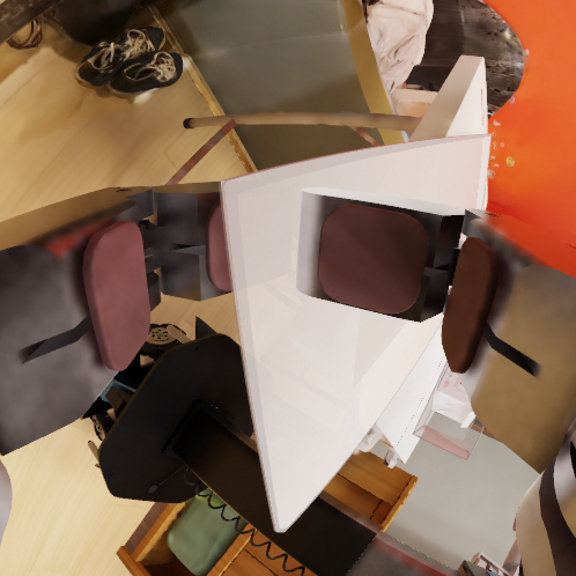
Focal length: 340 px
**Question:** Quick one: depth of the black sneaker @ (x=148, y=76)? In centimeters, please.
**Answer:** 59.8 centimetres.

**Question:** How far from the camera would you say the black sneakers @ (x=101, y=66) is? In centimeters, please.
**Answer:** 53.6 centimetres.

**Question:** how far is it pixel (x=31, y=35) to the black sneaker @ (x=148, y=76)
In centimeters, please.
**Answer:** 29.1 centimetres.

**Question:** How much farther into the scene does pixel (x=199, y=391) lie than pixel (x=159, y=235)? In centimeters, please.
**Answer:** 69.1 centimetres.

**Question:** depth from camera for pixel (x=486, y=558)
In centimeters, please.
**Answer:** 67.7 centimetres.

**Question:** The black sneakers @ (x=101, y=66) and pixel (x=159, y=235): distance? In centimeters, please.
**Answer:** 73.4 centimetres.

